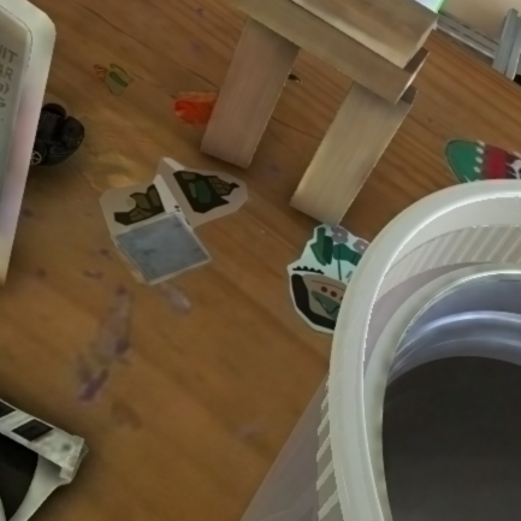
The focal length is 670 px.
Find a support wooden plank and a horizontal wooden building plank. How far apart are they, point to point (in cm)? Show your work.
Support wooden plank: at (337, 172), depth ≈ 28.8 cm
Horizontal wooden building plank: at (351, 54), depth ≈ 24.9 cm
Offset across the image ≈ 4.2 cm
Depth offset = 28.8 − 24.9 = 3.9 cm
Total distance = √(offset across the image² + depth offset²) = √(4.2² + 3.9²) = 5.7 cm
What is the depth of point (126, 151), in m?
0.30
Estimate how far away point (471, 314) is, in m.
0.14
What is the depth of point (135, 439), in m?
0.21
